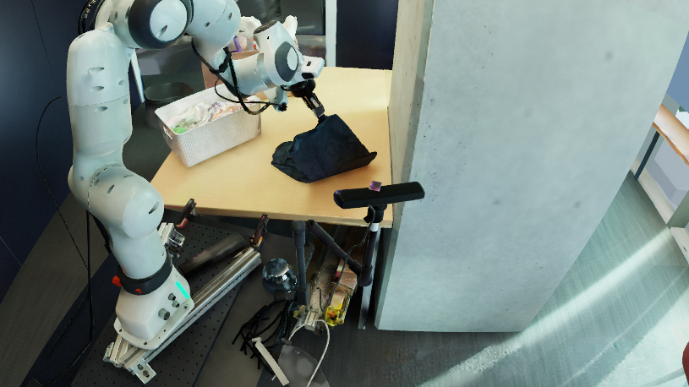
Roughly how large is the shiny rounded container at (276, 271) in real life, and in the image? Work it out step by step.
Actual size ≈ 8.4 cm
Edges: (279, 258), (279, 291)
Apparent size = 291 - 258 = 33 px
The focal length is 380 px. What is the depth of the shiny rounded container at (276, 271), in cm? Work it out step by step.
Depth = focal length · actual size / apparent size = 380 · 8.4 / 33 = 96.7 cm
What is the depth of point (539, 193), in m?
1.093
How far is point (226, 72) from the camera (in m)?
0.823
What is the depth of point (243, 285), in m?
0.978
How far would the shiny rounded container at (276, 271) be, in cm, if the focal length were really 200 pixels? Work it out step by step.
Depth = focal length · actual size / apparent size = 200 · 8.4 / 33 = 50.9 cm
